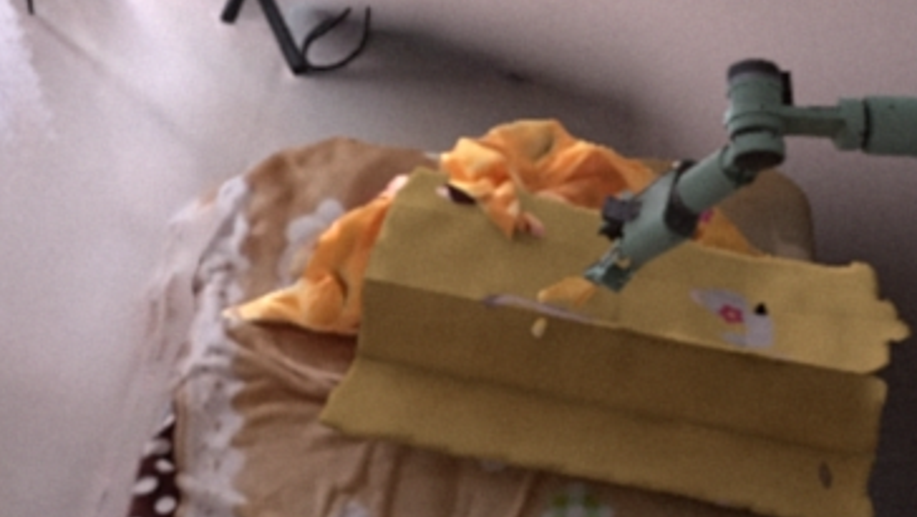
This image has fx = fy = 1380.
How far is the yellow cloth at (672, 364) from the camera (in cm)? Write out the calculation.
Real size ≈ 69.6 cm
Edges: (360, 295), (881, 411)
Size in pixels = √((881 − 360)² + (411 − 295)²) = 534 px
Depth = focal length × real size ÷ size in pixels = 1380 × 69.6 ÷ 534 = 179.9 cm
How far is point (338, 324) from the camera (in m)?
2.002
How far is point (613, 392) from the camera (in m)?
1.842
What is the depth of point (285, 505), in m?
1.799
